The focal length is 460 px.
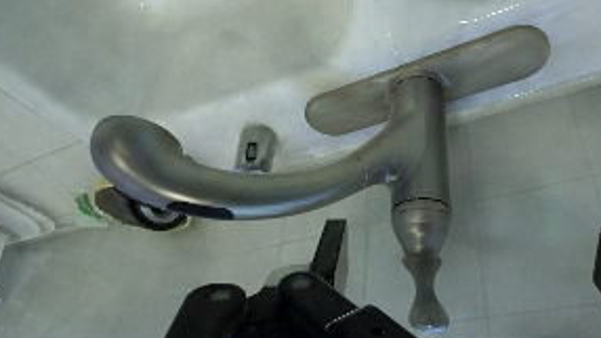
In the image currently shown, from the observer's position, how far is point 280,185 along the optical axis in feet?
1.071

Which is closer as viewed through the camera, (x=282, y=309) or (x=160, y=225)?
(x=282, y=309)

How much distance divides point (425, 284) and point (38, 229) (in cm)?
71.9

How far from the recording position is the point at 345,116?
1.639 ft

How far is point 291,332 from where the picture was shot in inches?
4.37

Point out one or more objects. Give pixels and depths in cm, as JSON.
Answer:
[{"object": "faucet", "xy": [152, 166], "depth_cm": 30.6}]

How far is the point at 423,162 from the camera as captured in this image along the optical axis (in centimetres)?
37.0

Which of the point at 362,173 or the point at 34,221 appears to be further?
the point at 34,221

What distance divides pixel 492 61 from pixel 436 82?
57 millimetres

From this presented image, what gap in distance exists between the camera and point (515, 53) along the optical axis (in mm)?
398

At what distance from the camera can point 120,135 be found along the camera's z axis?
0.305 metres

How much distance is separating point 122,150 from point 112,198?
1.195ft

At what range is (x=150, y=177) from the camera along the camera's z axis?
30.5 cm

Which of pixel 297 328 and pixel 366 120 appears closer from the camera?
pixel 297 328

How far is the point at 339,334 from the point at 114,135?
0.252 meters

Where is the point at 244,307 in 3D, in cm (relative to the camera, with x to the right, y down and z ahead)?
(-1.2, 3.2, 11.1)

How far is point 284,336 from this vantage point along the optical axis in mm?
111

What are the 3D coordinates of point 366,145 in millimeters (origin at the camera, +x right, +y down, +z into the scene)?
(58, -19, 378)
